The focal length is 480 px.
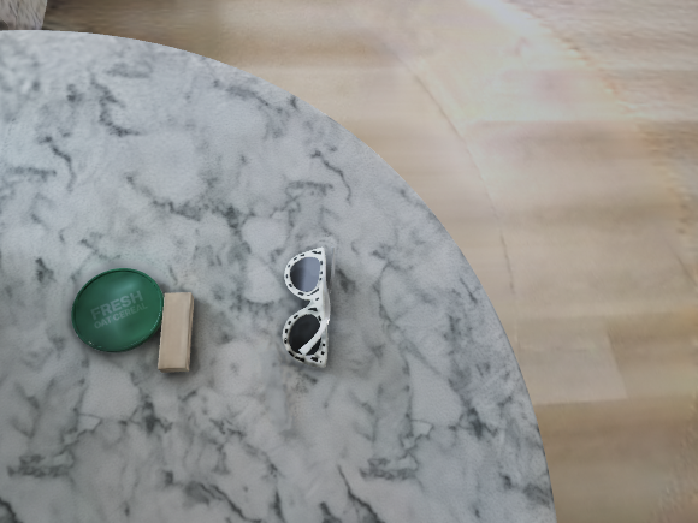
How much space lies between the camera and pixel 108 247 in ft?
1.56

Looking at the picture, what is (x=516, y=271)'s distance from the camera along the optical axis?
138.8 cm

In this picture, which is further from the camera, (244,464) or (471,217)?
(471,217)

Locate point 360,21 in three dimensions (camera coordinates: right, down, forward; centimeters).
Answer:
(3.6, -84.8, 173.9)

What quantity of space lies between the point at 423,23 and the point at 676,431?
1.51 m

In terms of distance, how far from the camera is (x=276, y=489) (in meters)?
0.40

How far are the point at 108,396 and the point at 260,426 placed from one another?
5.51 inches

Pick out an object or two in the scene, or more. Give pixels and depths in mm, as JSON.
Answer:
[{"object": "wooden block", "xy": [175, 342], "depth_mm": 429}, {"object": "green lid", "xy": [137, 299], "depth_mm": 452}]

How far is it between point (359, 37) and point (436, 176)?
602mm

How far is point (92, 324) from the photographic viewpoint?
43.7 centimetres

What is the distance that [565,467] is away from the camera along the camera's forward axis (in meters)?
1.17

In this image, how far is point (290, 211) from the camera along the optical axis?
1.710 ft

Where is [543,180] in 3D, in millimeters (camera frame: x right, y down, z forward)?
(604, -248, 1538)

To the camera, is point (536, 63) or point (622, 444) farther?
point (536, 63)

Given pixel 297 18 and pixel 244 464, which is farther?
pixel 297 18

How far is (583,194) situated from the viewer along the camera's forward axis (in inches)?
60.43

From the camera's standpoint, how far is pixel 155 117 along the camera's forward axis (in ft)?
1.81

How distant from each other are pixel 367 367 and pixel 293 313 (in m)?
0.09
